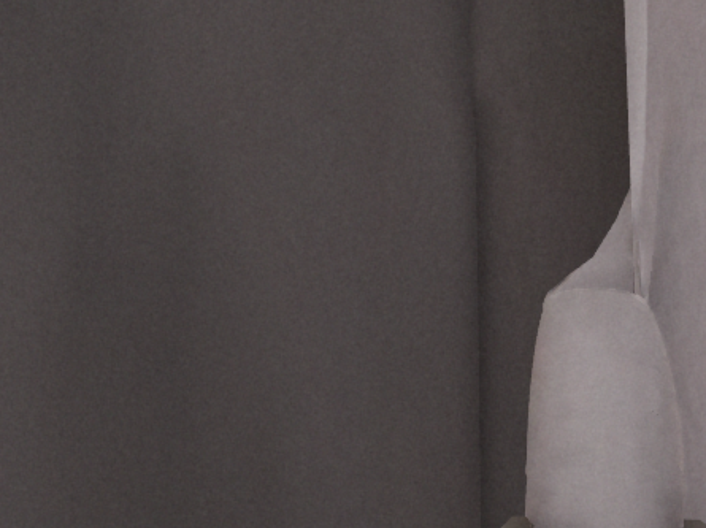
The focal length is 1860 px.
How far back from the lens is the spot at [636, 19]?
about 14.7 centimetres
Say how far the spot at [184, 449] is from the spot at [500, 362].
about 5.1 centimetres
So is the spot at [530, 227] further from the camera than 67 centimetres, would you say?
no
